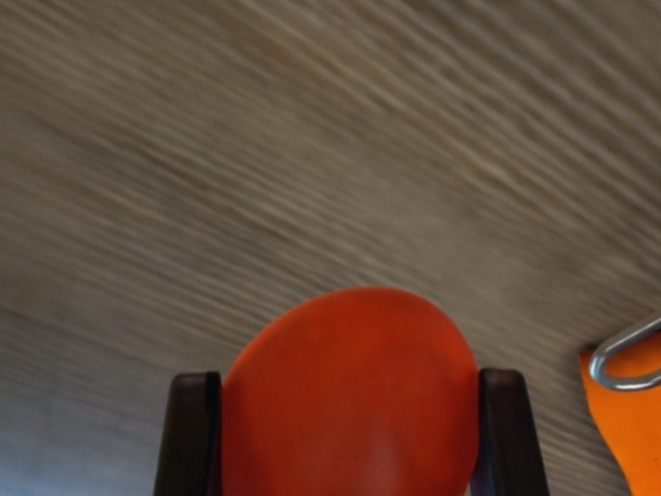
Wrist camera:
Operator: How far does the camera sit from point <248, 480>?
(1) 8 cm
(2) 11 cm
(3) 5 cm
(4) 3 cm
Robot: 2
Operator: Camera-to-point <111, 32> range?
(1) 32 cm
(2) 15 cm
Robot: 2
Operator: Of point <483, 226> and point <624, 18>, is the latter farther from the camera?
(1) Yes
(2) No
Robot: 2
Operator: Next, the distance between point <401, 280> and point <483, 226>.
(1) 4 cm
(2) 12 cm
(3) 3 cm
(4) 7 cm
Robot: 3
Operator: Can you tell how much farther the camera is from point <660, 418> than from point <128, 29>?
(1) 22 cm
(2) 6 cm
(3) 3 cm
(4) 12 cm
Robot: 2
Operator: What's the depth of point <401, 280> in this frame?
(1) 9 cm
(2) 43 cm
(3) 4 cm
(4) 20 cm
Robot: 4
Operator: what is distance between point <128, 29> and point <248, 480>
(1) 26 cm
(2) 15 cm
(3) 5 cm
(4) 9 cm
Robot: 4
